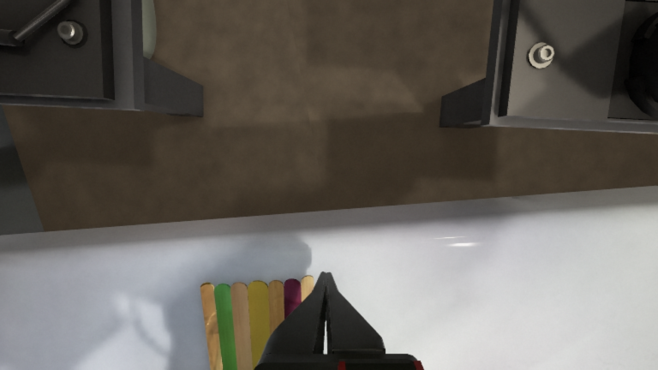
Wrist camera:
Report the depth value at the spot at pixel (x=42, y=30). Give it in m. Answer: The camera is 0.189 meters from the spot at pixel (x=42, y=30).
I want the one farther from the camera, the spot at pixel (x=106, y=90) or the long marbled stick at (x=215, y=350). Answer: The long marbled stick at (x=215, y=350) lies farther out.
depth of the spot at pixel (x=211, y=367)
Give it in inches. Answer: Its depth is about 9.1 inches.
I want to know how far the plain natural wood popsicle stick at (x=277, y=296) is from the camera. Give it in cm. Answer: Estimated at 22.4 centimeters.
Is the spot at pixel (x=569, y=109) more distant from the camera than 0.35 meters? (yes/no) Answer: no
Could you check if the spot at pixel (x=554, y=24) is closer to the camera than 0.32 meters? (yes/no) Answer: yes
